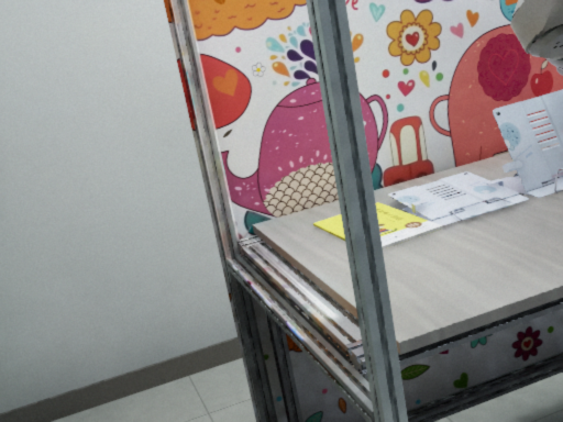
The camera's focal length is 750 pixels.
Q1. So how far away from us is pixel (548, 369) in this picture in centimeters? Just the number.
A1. 200

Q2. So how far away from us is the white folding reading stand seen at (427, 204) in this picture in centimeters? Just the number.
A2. 157

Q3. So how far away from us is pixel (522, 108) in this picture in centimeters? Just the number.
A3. 162

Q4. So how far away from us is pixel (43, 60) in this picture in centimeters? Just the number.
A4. 228

